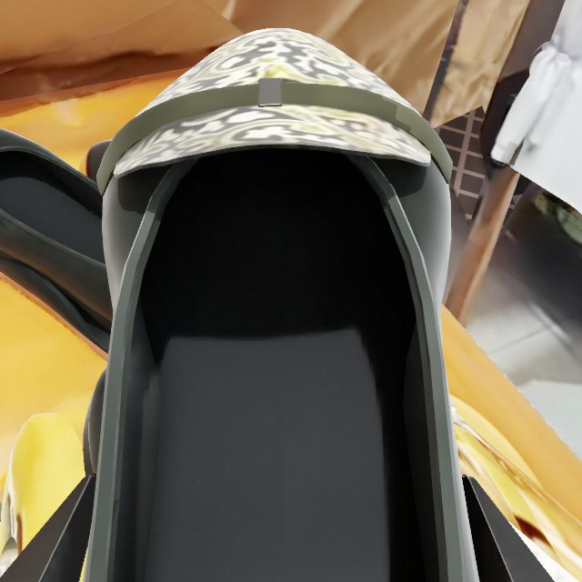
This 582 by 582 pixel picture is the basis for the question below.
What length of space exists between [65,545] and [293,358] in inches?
2.68

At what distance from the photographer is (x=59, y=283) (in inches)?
16.78

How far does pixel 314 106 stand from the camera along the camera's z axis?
13.6 cm

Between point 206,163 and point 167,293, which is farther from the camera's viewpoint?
point 206,163

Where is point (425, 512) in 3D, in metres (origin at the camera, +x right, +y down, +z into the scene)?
(0.026, 0.043, 0.124)

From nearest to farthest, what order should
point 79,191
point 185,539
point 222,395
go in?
point 185,539 → point 222,395 → point 79,191

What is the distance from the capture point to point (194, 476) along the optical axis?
135 mm

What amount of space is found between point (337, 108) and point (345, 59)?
5.5 centimetres

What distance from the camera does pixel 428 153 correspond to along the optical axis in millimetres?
140

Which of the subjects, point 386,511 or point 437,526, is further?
point 386,511

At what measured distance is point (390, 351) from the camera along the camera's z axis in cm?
15.3

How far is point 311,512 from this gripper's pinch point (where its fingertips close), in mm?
17

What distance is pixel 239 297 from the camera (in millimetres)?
165

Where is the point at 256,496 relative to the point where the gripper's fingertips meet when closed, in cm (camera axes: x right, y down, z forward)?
(-0.5, 0.9, 1.3)

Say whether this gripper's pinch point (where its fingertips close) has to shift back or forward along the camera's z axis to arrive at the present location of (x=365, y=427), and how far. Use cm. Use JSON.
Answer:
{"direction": "forward", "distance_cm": 2.3}

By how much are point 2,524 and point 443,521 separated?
31.0 cm

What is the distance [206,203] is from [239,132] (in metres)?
0.07

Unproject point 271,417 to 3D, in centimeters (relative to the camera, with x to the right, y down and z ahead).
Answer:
(-0.4, 2.9, 14.3)

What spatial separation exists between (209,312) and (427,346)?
6.9 centimetres

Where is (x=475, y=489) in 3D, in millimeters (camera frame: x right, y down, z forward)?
(32, 34, 109)

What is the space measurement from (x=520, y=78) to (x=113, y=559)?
1.81m

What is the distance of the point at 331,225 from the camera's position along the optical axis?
180mm

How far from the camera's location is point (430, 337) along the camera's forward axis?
109 millimetres

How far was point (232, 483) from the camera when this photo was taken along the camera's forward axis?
0.438 ft

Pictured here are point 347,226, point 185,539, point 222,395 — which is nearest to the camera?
point 185,539

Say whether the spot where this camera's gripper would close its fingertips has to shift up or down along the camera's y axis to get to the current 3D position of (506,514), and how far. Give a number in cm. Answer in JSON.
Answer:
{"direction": "down", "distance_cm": 10.4}

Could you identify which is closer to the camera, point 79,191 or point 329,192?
point 329,192
